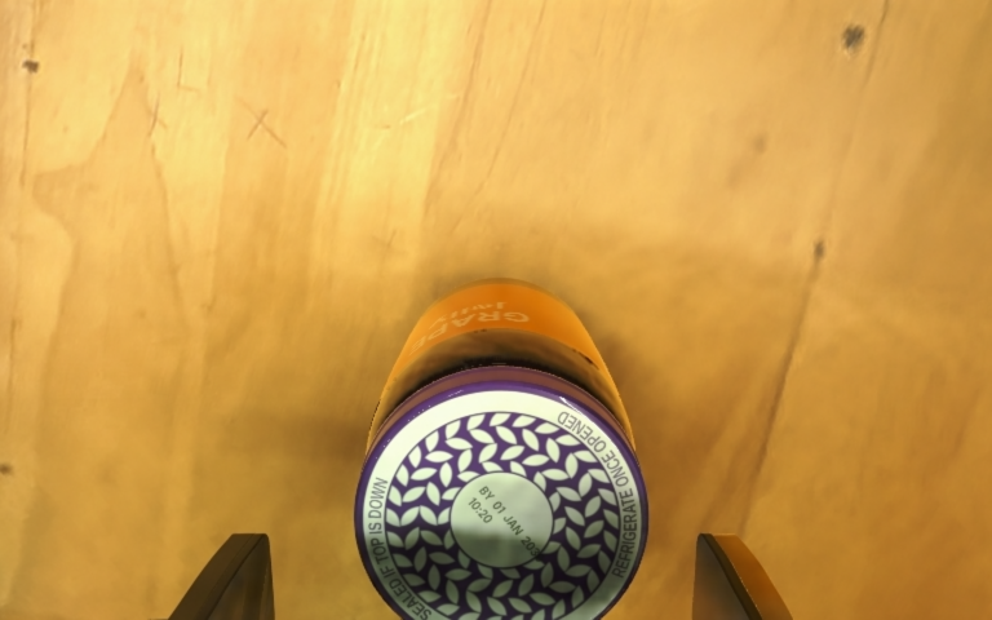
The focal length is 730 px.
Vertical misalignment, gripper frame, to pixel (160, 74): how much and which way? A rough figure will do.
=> Up: 5 in.
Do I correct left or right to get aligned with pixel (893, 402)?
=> Right.
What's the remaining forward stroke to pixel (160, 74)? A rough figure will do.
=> About 5 in.
